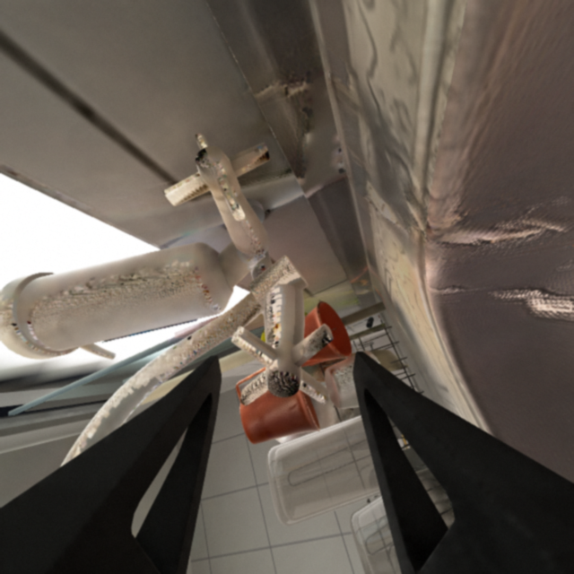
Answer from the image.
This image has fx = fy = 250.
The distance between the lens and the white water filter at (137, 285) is 16 centimetres.
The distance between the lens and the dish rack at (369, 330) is 65 centimetres.
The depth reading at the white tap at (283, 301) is 14 centimetres.
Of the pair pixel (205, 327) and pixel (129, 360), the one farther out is pixel (129, 360).
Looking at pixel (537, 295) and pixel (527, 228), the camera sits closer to pixel (527, 228).
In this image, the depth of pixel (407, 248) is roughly 15 centimetres.
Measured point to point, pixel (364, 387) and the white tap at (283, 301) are 6 centimetres apart.
